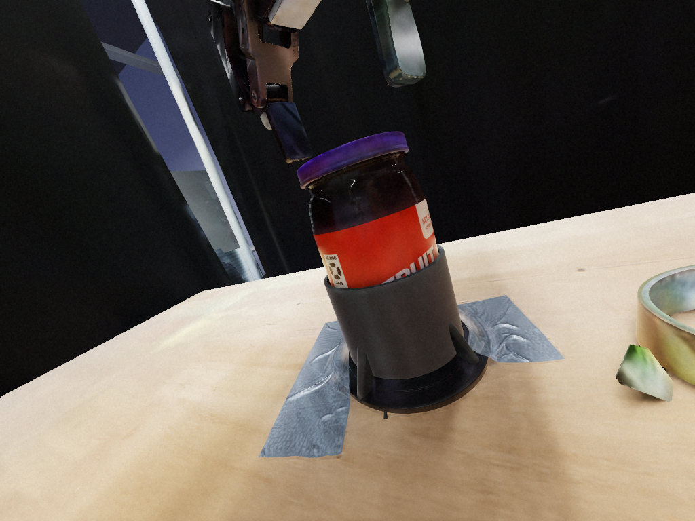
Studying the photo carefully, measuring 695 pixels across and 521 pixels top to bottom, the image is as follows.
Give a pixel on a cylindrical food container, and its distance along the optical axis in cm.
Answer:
[365, 205], 10.8 cm

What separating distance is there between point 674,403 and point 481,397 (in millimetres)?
66

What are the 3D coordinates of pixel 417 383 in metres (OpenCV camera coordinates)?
(0.038, 0.068, 0.125)

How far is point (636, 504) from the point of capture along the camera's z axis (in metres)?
0.069

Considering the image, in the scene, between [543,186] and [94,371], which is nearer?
[94,371]

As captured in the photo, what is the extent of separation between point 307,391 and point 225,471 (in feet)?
0.182

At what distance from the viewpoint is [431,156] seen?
1.665 feet

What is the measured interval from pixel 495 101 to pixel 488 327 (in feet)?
1.775

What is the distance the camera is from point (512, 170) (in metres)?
0.506

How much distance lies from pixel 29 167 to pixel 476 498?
0.805 metres

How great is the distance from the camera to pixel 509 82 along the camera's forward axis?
0.454 meters

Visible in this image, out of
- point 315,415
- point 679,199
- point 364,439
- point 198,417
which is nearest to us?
point 364,439

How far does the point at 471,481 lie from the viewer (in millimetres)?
86

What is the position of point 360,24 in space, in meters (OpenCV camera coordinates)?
(0.026, -0.493, 0.472)

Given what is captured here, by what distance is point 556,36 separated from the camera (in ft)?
1.336

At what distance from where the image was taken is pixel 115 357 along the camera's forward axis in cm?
35.1

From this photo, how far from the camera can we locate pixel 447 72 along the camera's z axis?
50.1 cm

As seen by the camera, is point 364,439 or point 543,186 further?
point 543,186
